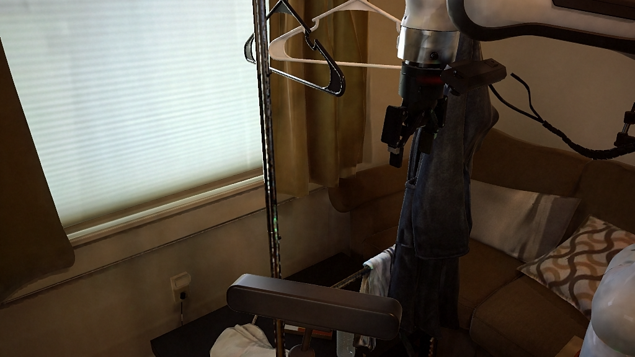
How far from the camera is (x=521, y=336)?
5.044 ft

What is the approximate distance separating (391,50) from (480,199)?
0.949 m

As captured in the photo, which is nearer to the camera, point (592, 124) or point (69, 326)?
point (69, 326)

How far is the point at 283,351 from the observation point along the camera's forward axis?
1042 millimetres

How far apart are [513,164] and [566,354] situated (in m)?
1.228

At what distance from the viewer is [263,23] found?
0.762m

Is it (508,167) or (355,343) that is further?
(508,167)

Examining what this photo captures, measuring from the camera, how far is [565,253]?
65.61 inches

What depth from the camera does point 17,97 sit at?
126.1cm

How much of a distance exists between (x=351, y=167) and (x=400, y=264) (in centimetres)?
104.4

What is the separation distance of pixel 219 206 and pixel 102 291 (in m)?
0.572

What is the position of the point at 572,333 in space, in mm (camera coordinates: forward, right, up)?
(1541, 894, -546)

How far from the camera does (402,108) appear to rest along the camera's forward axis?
67.1 centimetres

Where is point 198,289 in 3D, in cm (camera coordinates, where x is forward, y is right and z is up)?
(208.1, -56.3, -52.5)

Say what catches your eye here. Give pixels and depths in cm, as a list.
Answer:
- black hanger (336, 79): 68.7 cm
- white hanger (275, 51): 101.2 cm
- clothes rack (268, 145): 84.4 cm

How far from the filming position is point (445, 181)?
3.311 feet

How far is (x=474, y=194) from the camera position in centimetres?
215.8

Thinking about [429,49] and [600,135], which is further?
[600,135]
